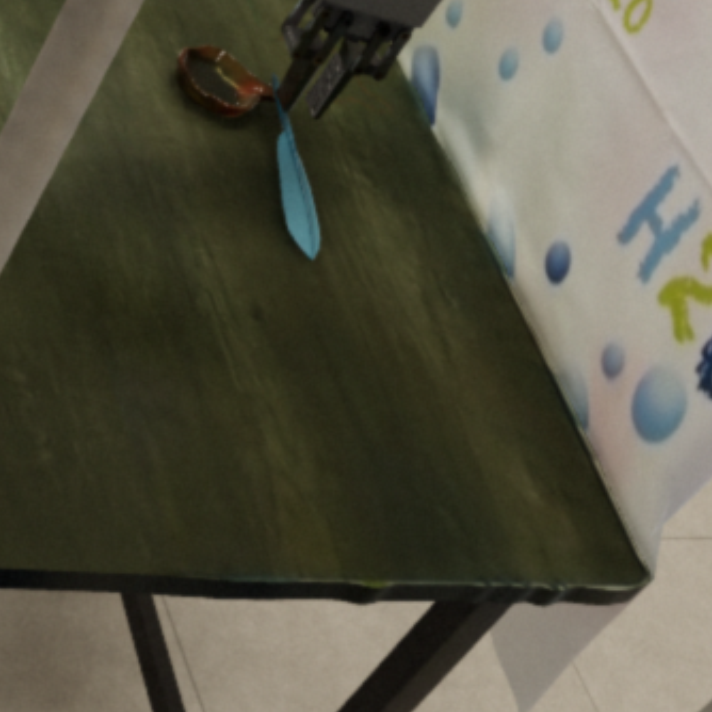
> Which is the more distant of the spot at pixel (x=525, y=587) and the spot at pixel (x=678, y=681)?
Checking the spot at pixel (x=525, y=587) against the spot at pixel (x=678, y=681), the farther from the camera turns out to be the spot at pixel (x=678, y=681).
> What's the range from the camera to the glossy reddish-brown container at (x=216, y=92)? I need it in meters.
From the viewpoint of this photo, the glossy reddish-brown container at (x=216, y=92) is 1.4 m away.
> Distance of the blue feather quill pen at (x=295, y=190) from camera < 3 m?
yes
> How far away does the spot at pixel (x=122, y=685) sit from the point where this was shot? I need it in meters.
The estimated depth of the spot at pixel (x=122, y=685) from the camera is 1.9 m.
> How far back from the lens is the spot at pixel (x=105, y=96)? I need it in meters.
Looking through the camera, the spot at pixel (x=105, y=96) is about 1.4 m away.
